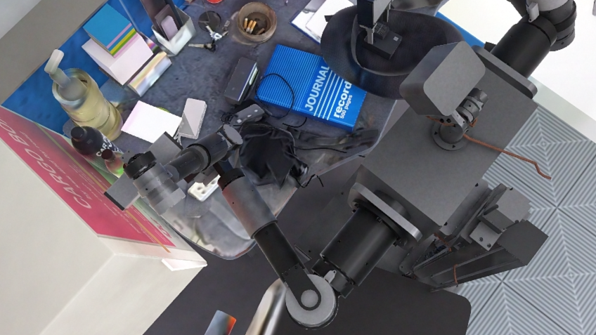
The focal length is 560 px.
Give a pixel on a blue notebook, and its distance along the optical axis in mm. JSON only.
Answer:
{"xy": [317, 98], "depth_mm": 1550}

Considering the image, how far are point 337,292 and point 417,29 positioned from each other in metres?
0.880

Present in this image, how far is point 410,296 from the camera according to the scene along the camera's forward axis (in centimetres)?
181.3

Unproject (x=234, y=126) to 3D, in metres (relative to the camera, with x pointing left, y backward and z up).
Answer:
(0.173, -1.531, 0.111)

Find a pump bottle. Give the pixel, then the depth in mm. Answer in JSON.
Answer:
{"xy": [68, 90], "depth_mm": 1317}

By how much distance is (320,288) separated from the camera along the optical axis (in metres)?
0.972

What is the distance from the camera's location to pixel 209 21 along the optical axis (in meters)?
1.654

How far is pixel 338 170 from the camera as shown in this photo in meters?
2.444

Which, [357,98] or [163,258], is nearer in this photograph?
[163,258]

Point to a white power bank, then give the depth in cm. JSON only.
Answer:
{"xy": [192, 116], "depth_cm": 155.2}

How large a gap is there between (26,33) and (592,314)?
224.0 cm

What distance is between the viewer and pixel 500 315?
2.264m

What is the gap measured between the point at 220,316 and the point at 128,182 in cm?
77.6

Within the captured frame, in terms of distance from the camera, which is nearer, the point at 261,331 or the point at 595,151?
the point at 261,331

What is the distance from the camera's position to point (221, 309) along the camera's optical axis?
2299mm

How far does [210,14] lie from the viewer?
166.1 cm

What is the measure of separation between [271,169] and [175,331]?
3.641 ft

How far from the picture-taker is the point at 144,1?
1.432 metres

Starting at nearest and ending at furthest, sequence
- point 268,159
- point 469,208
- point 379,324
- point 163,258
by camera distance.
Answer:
point 163,258, point 469,208, point 268,159, point 379,324

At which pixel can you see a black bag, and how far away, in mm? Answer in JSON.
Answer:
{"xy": [277, 157], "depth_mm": 1491}

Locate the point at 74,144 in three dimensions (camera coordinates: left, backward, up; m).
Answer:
(0.534, -1.346, 0.055)
